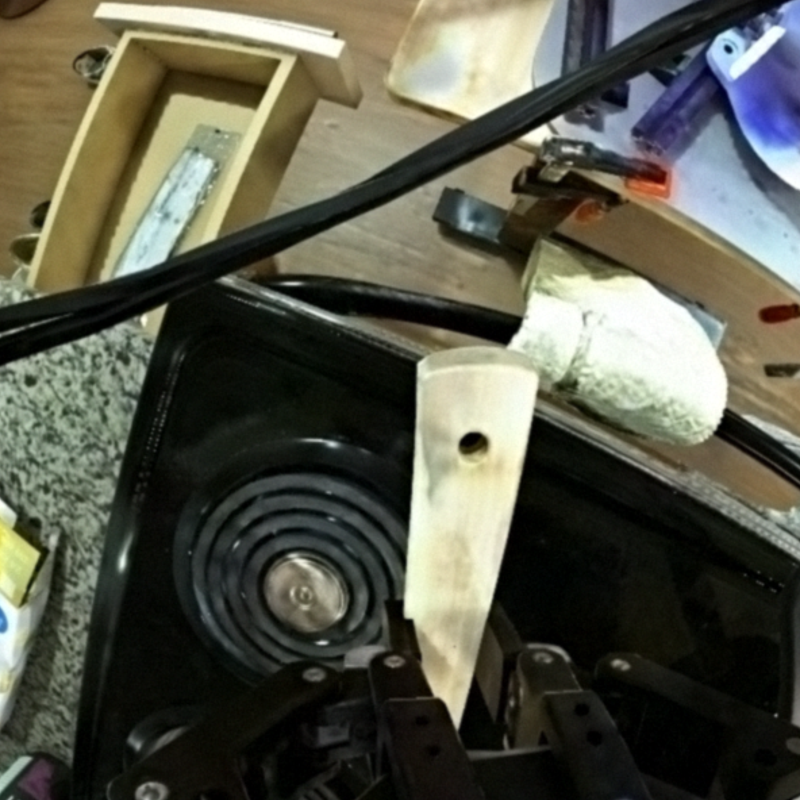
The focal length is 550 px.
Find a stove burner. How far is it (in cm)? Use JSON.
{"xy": [306, 603], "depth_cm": 32.9}
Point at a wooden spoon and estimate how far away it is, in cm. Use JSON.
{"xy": [477, 492], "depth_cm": 12.7}
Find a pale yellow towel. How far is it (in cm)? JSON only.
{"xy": [614, 381], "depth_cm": 33.0}
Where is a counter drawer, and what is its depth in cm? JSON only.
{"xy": [268, 79], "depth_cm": 39.6}
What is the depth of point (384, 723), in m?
0.093
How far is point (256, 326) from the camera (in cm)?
29.5
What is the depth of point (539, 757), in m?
0.087
